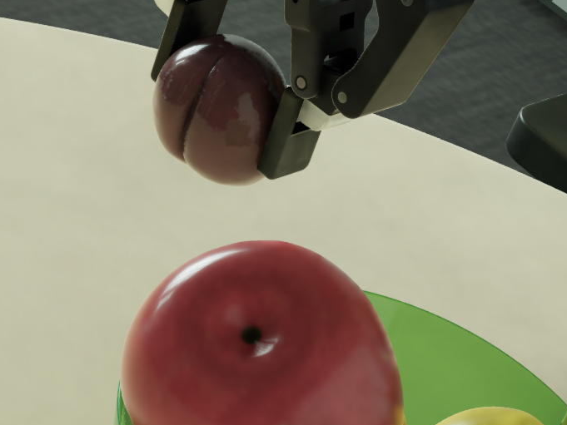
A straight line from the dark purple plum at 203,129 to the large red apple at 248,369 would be 22.1 cm long.
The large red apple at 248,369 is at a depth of 58.6 cm.
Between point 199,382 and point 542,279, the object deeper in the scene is point 542,279.
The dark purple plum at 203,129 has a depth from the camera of 79.4 cm.
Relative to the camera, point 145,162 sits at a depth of 87.2 cm.
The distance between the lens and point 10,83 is 88.7 cm.
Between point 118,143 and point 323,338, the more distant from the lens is point 118,143.
